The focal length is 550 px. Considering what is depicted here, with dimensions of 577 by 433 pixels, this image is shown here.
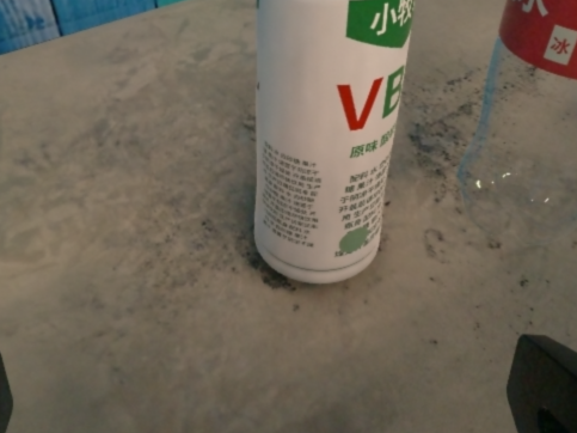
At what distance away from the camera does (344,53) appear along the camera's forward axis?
0.602 feet

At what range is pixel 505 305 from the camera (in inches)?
10.67

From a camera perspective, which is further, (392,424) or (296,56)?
(392,424)

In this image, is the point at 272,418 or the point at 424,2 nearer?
the point at 272,418

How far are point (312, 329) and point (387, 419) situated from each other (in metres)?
0.051

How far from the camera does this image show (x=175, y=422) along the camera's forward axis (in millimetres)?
226

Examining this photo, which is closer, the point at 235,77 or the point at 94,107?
the point at 94,107

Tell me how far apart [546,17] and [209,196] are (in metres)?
0.192

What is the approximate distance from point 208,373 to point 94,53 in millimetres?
304

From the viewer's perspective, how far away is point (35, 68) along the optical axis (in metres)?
0.418

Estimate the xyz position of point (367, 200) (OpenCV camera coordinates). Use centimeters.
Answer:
(3.4, -0.7, 23.9)

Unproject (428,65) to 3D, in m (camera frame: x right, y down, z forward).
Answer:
(0.109, -0.118, 0.430)

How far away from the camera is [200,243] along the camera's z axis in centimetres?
29.5

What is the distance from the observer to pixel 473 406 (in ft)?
0.771

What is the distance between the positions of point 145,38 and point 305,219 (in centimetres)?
29.2

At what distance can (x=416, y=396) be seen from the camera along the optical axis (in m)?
0.237

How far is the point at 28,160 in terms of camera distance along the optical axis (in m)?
0.340
